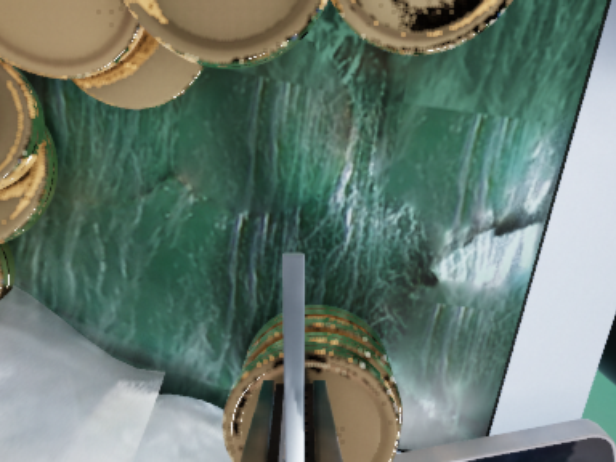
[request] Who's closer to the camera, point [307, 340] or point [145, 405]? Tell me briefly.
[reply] That's point [307, 340].
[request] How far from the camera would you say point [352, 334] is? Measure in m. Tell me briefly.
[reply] 0.187 m or so.
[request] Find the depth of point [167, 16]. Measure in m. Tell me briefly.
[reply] It's 0.137 m away.
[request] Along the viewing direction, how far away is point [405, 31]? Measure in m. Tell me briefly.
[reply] 0.155 m or so.
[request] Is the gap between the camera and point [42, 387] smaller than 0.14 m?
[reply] No.
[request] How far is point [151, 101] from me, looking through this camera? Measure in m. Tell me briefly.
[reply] 0.186 m or so.
